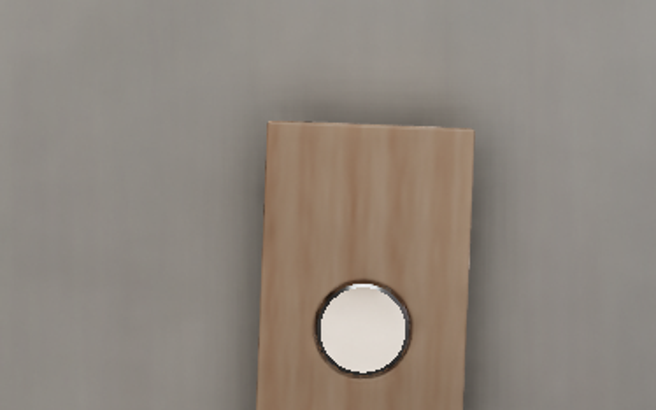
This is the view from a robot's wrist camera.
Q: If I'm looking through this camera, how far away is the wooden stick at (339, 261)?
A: Relative to the camera, the wooden stick at (339, 261) sits at a depth of 9.0cm.
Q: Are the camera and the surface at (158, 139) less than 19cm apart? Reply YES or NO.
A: YES
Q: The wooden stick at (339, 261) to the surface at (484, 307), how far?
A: The Euclidean distance from the wooden stick at (339, 261) to the surface at (484, 307) measures 1.6cm.
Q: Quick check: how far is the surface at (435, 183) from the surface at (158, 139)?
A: The vector from the surface at (435, 183) to the surface at (158, 139) has a length of 2.6cm.
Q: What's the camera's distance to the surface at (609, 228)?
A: The surface at (609, 228) has a depth from the camera of 9.7cm.
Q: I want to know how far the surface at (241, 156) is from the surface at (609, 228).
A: Taking depth into account, the surface at (241, 156) and the surface at (609, 228) are 3.4cm apart.
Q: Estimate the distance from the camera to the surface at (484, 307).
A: From the lens, the surface at (484, 307) is about 9.8cm away.
